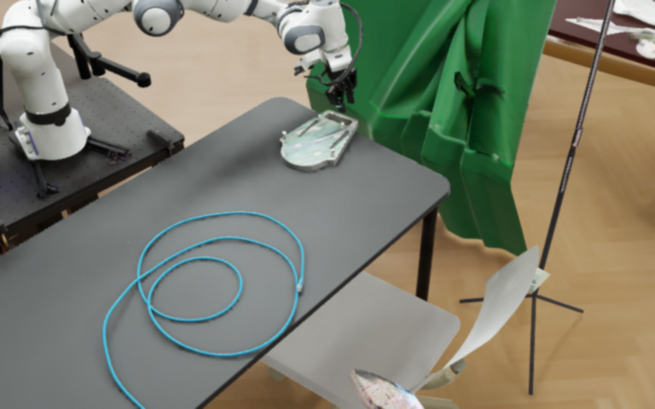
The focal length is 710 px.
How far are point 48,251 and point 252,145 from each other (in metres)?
0.640

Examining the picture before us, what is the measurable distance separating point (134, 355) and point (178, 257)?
296 mm

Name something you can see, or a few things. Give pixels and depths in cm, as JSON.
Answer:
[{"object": "slotted plate", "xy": [327, 134], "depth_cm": 207.8}, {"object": "blue cable", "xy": [298, 286], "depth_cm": 163.6}]

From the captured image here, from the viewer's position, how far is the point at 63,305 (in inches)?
63.96

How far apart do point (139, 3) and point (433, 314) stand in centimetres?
112.7

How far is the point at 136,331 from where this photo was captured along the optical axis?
5.136 feet

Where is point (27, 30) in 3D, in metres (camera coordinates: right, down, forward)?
(-0.713, -0.415, 1.682)

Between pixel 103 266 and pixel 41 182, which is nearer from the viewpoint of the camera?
pixel 103 266

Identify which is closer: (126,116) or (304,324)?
(304,324)

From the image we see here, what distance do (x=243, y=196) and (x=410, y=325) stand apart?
580 millimetres

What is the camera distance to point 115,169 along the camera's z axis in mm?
1970

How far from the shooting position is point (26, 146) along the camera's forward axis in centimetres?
196.1

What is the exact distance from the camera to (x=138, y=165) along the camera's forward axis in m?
2.008

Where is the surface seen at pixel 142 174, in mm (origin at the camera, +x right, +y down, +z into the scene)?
(-517, -85, 1980)

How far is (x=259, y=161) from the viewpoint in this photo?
6.621 feet

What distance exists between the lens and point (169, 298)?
5.370 feet

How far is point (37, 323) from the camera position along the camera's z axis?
5.204 feet
